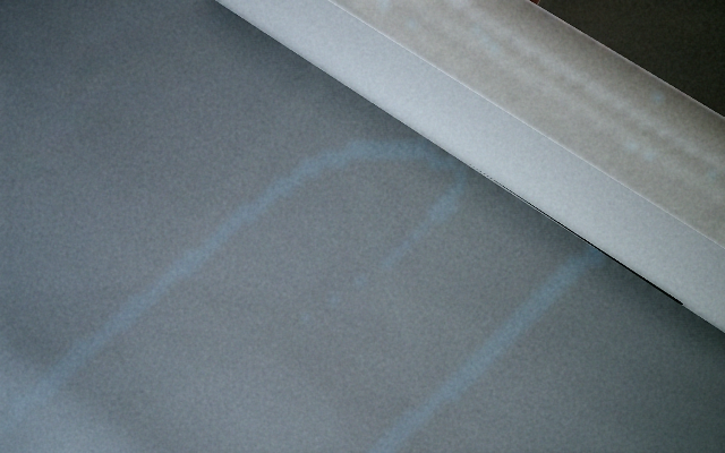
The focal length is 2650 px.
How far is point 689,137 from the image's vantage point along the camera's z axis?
34.0 cm

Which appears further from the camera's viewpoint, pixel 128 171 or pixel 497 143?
pixel 128 171

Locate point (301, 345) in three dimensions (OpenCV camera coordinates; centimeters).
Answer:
(-1.1, 2.2, 49.1)

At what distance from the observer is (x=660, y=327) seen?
0.495m

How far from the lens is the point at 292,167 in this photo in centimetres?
52.2

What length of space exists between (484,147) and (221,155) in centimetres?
8.4

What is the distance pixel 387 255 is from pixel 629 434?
0.199 feet

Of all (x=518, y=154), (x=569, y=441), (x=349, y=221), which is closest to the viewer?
(x=518, y=154)

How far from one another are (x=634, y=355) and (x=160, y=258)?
0.092 metres

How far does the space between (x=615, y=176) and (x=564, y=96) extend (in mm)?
12

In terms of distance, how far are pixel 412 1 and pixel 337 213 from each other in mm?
156

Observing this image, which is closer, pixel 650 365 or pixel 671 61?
pixel 650 365

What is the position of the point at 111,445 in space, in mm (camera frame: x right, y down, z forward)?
(-45, 39, 475)

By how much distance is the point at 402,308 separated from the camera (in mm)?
498

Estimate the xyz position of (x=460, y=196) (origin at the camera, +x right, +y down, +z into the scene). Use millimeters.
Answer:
(19, -6, 517)

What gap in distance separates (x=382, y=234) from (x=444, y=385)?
38 millimetres

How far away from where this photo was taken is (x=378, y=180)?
0.520m

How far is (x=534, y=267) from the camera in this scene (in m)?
0.505

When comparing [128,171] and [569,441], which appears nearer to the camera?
[569,441]

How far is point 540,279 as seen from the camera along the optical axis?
1.650ft

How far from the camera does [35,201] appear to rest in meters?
0.515

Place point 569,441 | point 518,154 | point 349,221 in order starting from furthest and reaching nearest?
point 349,221 → point 569,441 → point 518,154

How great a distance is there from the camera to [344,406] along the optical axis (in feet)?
1.582
